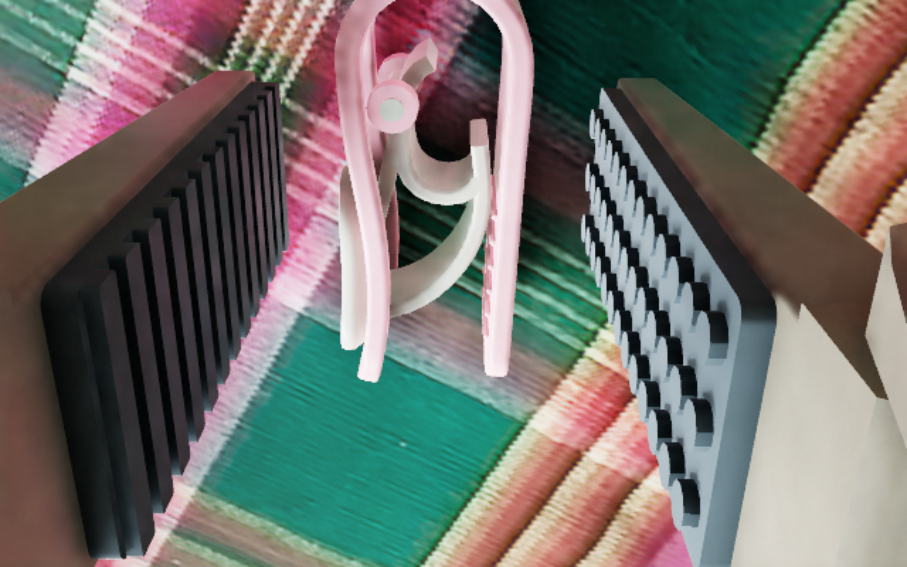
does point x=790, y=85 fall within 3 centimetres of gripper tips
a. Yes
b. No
b
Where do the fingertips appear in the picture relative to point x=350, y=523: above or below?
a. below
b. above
b
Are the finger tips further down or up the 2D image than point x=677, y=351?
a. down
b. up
b
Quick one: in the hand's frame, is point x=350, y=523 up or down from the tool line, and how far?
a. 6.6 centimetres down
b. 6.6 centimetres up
a
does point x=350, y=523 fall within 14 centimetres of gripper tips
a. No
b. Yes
b
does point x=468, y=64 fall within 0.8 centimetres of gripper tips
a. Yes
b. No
b
